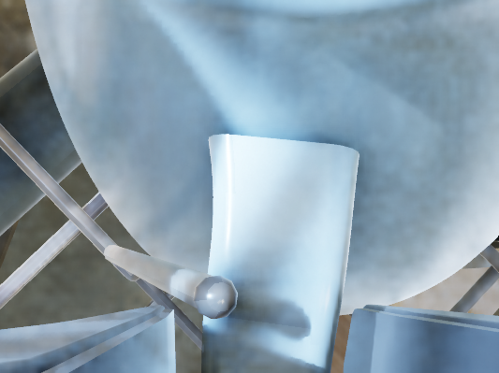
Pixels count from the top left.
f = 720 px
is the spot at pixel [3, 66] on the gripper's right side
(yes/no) no
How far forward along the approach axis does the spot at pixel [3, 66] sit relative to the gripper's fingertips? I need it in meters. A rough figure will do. 0.19
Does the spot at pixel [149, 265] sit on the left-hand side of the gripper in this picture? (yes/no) yes
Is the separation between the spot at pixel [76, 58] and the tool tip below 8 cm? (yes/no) yes
